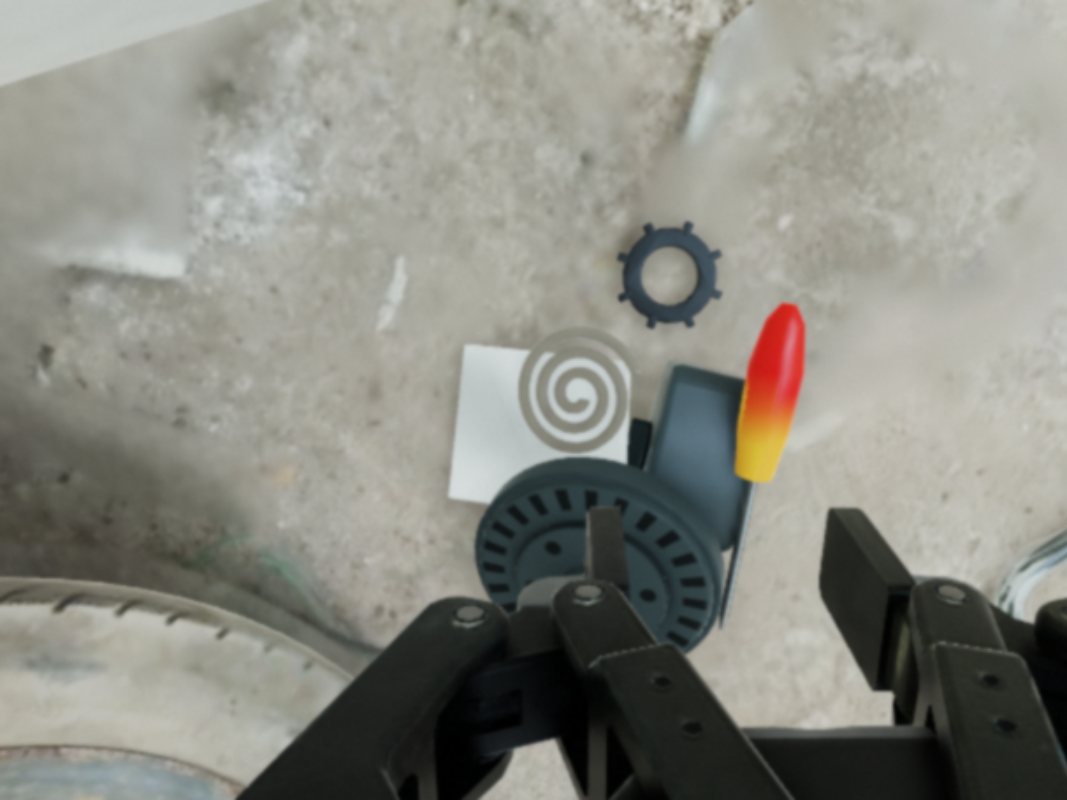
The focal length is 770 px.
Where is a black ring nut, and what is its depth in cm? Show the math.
Location: (707, 290)
Edge pixels: (669, 226), (669, 323)
Apparent span = 323 − 226 = 97 px
Actual span ≈ 4.6 cm
Depth = focal length × actual span ÷ apparent span = 770 × 4.6 ÷ 97 = 36.5 cm
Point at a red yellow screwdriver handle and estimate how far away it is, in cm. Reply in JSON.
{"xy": [779, 350], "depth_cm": 31.8}
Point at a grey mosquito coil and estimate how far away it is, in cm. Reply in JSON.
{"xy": [614, 422], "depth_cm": 35.3}
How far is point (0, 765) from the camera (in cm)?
28.9
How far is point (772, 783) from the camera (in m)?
0.078
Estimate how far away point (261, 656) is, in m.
0.343
